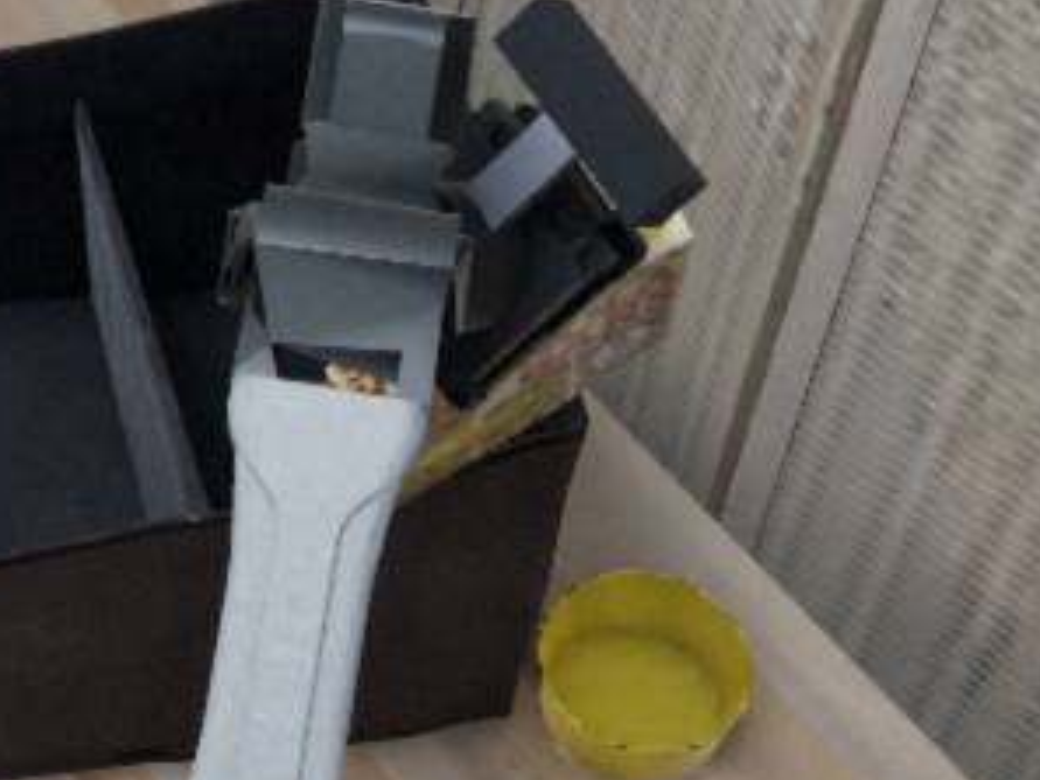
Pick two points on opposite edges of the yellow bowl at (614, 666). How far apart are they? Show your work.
Physical span ≈ 11.5 cm
Edge pixels: (540, 676), (751, 676)
Apparent span = 751 - 540 = 211 px
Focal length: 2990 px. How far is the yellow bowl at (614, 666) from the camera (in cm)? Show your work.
Distance = focal length × physical span / apparent span = 2990 × 11.5 / 211 = 163.0 cm
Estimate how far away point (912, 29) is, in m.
1.476
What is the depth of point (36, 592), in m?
1.423
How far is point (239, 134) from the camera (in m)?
1.688
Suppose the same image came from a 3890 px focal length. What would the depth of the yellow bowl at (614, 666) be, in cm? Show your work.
Distance = focal length × physical span / apparent span = 3890 × 11.5 / 211 = 212.0 cm
